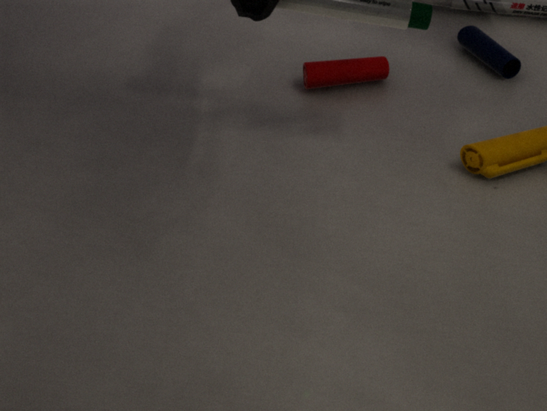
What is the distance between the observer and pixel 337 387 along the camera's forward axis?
7.90 inches

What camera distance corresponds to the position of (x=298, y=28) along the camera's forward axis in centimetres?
41.1

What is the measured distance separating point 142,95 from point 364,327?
165 millimetres

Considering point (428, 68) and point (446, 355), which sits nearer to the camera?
point (446, 355)

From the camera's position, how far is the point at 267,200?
0.272 metres

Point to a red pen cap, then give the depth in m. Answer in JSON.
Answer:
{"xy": [318, 70], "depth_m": 0.341}

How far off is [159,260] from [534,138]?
15.5 cm

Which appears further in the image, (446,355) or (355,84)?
(355,84)

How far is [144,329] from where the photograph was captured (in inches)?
8.47

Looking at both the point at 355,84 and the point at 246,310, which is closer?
the point at 246,310

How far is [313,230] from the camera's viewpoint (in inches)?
10.16

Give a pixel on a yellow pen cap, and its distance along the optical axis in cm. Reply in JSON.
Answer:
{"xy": [506, 153], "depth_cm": 28.9}

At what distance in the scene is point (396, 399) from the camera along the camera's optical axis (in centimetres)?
19.8

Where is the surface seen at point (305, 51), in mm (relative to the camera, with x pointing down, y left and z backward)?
(-78, -16, -385)

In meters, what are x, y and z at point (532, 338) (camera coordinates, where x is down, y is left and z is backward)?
(0.038, -0.075, -0.220)

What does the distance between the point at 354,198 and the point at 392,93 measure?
92 millimetres

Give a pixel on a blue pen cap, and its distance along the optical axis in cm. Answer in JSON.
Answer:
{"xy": [509, 62], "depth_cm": 37.3}

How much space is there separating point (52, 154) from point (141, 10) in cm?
15.8

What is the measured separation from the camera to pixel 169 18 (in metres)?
0.412

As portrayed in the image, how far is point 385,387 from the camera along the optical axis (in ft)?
0.662
